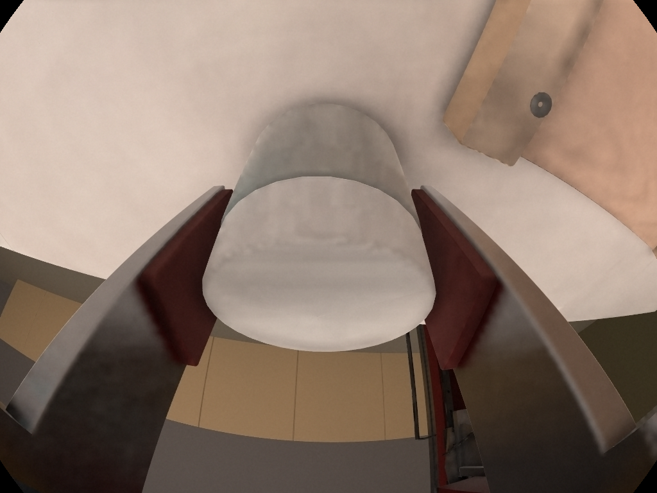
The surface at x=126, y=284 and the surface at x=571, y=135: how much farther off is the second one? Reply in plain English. Around 3.4 centimeters, I think.
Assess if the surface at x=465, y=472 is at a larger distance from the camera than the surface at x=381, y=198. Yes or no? Yes
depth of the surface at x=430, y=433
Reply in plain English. That's 46.9 centimeters.
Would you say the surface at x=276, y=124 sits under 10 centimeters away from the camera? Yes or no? Yes
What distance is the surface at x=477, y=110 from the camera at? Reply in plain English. The camera is 5.4 centimeters from the surface at x=477, y=110.
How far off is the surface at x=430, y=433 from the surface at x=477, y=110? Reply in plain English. Close to 63.9 centimeters.
